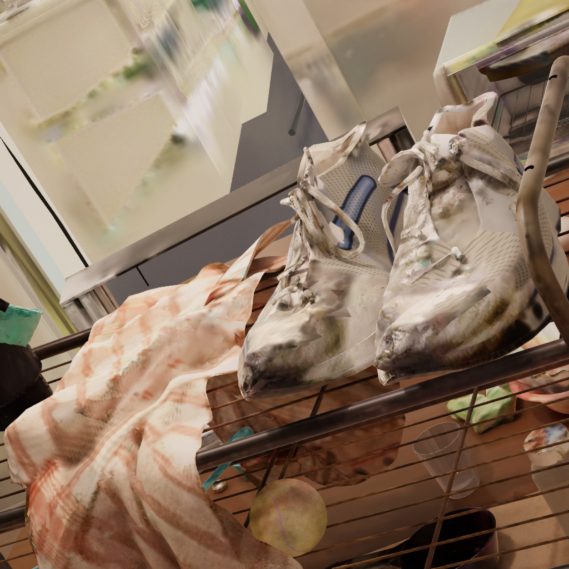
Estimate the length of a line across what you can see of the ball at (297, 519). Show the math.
Physical size ~ 6.4 cm
Endpoints: (255, 497), (324, 533)
Size in the image = sqrt((324 - 255)**2 + (533 - 497)**2) = 78 px
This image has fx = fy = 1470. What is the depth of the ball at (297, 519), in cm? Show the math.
Depth = focal length * physical size / size in the image = 1470 * 6.4 / 78 = 120.6 cm
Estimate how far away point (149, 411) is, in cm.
110.7
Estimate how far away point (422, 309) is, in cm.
92.3
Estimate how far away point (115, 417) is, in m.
1.135
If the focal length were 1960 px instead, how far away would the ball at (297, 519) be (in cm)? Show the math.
Depth = focal length * physical size / size in the image = 1960 * 6.4 / 78 = 160.8 cm
